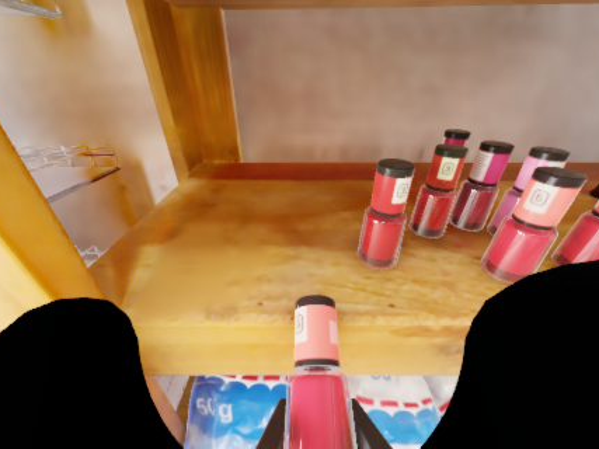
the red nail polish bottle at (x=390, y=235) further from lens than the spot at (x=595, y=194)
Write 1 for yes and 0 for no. 0
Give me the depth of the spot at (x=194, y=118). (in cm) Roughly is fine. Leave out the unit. 38
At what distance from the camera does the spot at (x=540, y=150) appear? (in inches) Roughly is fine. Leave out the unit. 7
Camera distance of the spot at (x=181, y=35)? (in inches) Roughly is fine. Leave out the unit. 13
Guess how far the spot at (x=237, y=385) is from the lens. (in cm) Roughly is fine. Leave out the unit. 22
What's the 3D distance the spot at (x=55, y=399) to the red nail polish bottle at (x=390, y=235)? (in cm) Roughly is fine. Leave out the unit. 16
